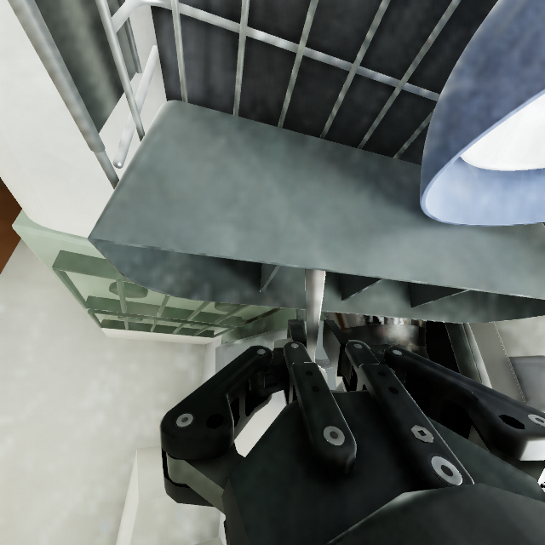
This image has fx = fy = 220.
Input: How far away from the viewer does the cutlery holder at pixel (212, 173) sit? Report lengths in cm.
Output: 11.5 cm.
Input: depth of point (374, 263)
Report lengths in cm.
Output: 11.6 cm.
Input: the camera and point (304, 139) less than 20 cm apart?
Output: Yes.
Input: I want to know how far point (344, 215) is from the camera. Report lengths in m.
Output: 0.126 m.
